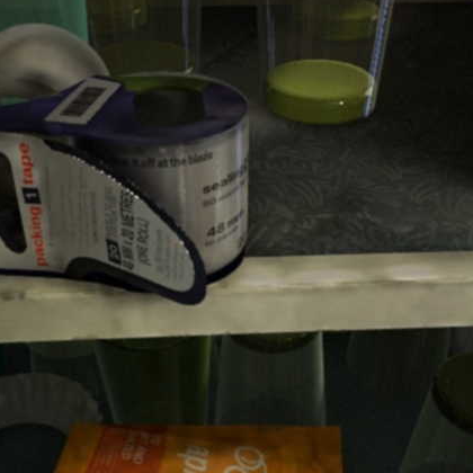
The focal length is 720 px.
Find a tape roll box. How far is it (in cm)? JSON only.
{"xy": [152, 179], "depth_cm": 21.2}
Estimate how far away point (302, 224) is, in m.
0.269
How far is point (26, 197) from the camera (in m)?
0.226
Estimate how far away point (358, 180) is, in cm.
29.5
